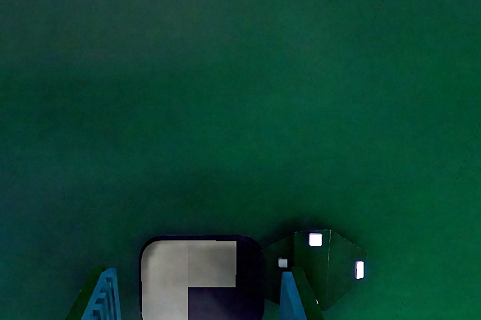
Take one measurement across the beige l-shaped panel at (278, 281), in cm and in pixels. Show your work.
True size: about 7.7 cm
Endpoints: (138, 286), (361, 279)
Apparent size = sqrt((361 - 138)^2 + (286 - 279)^2) = 223 px
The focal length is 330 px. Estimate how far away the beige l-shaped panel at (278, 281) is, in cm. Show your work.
Distance = focal length * true size / apparent size = 330 * 7.7 / 223 = 11.4 cm
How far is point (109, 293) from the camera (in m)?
0.099
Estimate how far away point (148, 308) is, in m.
0.116
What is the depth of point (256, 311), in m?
0.116
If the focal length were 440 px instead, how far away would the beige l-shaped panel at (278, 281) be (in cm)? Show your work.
Distance = focal length * true size / apparent size = 440 * 7.7 / 223 = 15.2 cm
